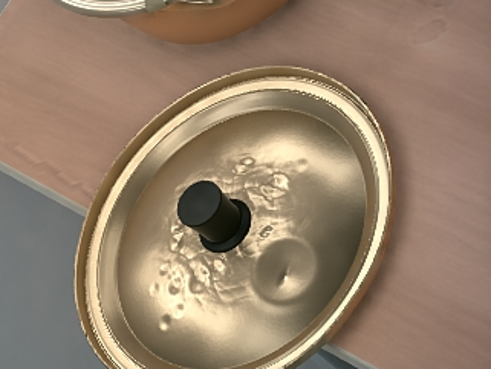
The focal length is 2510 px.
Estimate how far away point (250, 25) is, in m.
1.204
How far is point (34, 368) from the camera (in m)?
1.420
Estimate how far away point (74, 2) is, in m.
1.187
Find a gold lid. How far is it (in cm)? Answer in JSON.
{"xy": [167, 262], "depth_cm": 115.9}
